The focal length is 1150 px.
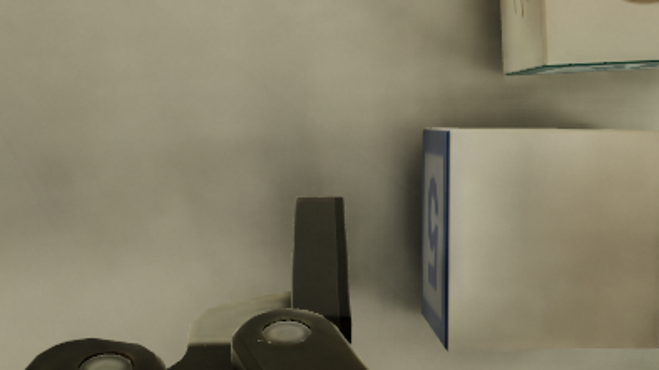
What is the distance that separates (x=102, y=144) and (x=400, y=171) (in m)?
0.05

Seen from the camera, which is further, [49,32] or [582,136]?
[49,32]

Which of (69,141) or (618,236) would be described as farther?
(69,141)

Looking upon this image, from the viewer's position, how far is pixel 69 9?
0.593 feet

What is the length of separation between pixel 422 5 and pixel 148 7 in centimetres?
4.2

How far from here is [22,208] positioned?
18.2 cm

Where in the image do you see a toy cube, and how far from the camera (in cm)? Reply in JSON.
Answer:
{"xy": [571, 226], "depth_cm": 15.4}

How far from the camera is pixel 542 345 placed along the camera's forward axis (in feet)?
0.51

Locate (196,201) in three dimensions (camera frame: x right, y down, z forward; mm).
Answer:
(-21, 3, 183)

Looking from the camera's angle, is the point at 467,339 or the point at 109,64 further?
the point at 109,64

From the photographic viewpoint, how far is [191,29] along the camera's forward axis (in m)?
0.18

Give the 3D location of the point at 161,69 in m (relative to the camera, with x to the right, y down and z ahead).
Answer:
(-0.026, -0.018, 0.182)

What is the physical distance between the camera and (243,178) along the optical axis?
18.3 centimetres

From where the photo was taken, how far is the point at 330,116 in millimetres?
183

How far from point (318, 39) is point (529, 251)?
2.01 inches

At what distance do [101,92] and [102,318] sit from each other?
3.5 centimetres

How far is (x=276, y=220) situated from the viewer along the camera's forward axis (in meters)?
0.18

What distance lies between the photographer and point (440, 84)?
18.3 centimetres
